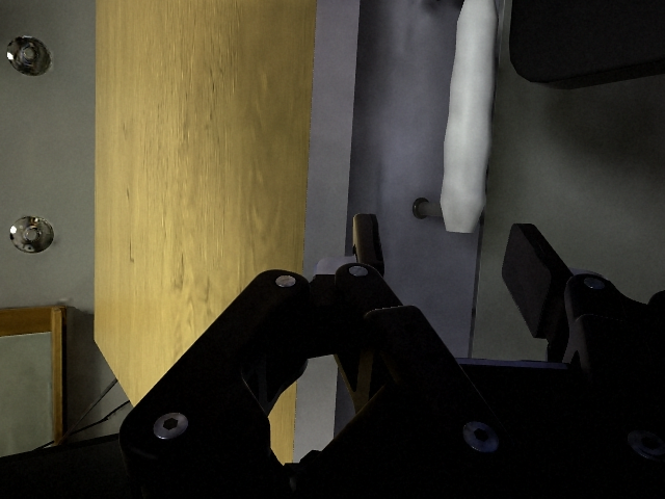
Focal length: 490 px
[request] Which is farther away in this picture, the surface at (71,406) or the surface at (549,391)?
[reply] The surface at (71,406)
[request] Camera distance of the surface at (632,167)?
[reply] Approximately 46.6 cm
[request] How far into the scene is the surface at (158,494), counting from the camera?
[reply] Approximately 7.7 cm
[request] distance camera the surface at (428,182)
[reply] Approximately 31.7 cm
